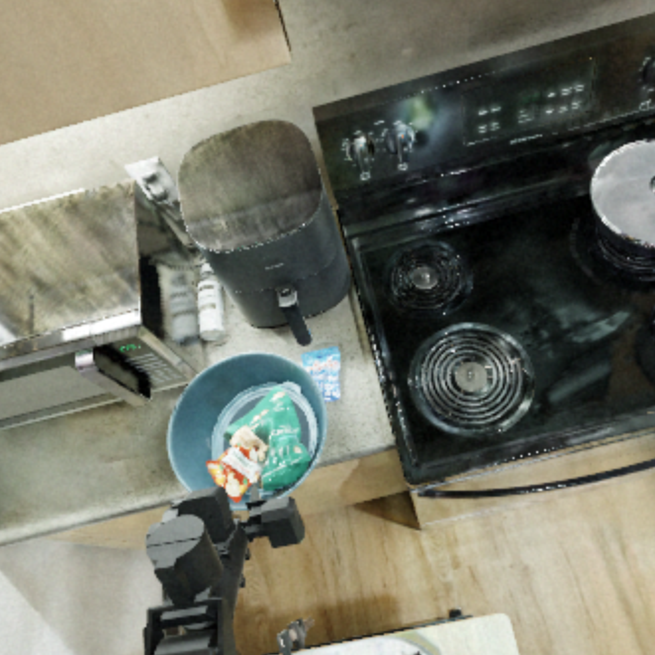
At what distance from the camera does the blue bowl @ (216, 382) appear (cm)? Tell me briefly. 102.7 cm from the camera.
At what distance from the camera does the black air fryer @ (248, 218) appear (cm)? Tell me briefly. 92.7 cm from the camera.
At what distance from the camera does the spot at pixel (260, 652) appear (cm)? Tell me briefly. 162.2 cm from the camera.
At what distance from the camera does the spot at pixel (38, 618) appear (cm)? Tell me briefly. 114.3 cm from the camera.
At what distance from the camera does the spot at pixel (173, 52) appear (cm)? Tell me briefly. 59.3 cm from the camera.
At what distance from the camera does the spot at pixel (278, 175) appear (cm)? Tell me briefly. 95.3 cm from the camera.
Nearer to camera: the spot at pixel (471, 566), or the spot at pixel (539, 20)? Answer in a sentence. The spot at pixel (539, 20) is nearer the lens.
